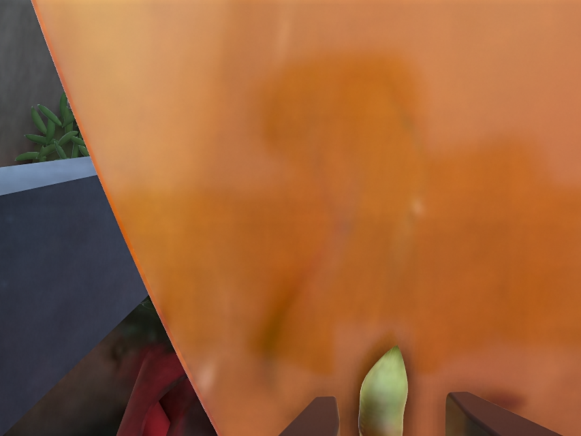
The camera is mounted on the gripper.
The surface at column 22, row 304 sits 32 centimeters from the gripper's fingertips.
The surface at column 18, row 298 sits 32 centimeters from the gripper's fingertips.
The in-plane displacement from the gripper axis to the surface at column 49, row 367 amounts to 20 centimeters left and 10 centimeters down.
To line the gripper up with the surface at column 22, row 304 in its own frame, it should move 20 centimeters left and 5 centimeters down.
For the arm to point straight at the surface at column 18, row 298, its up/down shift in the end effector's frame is 4 centimeters down.
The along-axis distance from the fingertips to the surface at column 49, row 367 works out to 28 centimeters.
